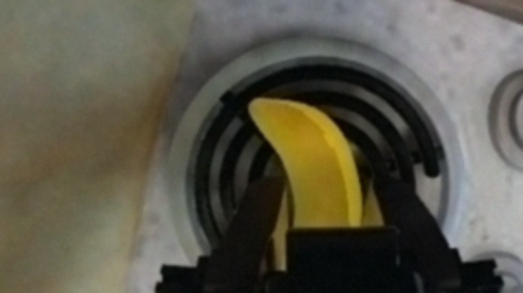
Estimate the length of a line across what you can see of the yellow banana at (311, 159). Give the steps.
Actual size ≈ 2.3 cm
Edge pixels: (286, 170), (348, 146)
Size in the image = √((348 - 286)² + (170 - 146)²) = 66 px
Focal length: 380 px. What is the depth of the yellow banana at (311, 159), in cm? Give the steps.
Depth = focal length × actual size / size in the image = 380 × 2.3 / 66 = 13.2 cm
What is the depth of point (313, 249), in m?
0.07
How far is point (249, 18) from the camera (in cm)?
17.6
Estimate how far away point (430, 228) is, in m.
0.10
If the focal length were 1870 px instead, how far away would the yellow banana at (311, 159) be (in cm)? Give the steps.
Depth = focal length × actual size / size in the image = 1870 × 2.3 / 66 = 65.2 cm
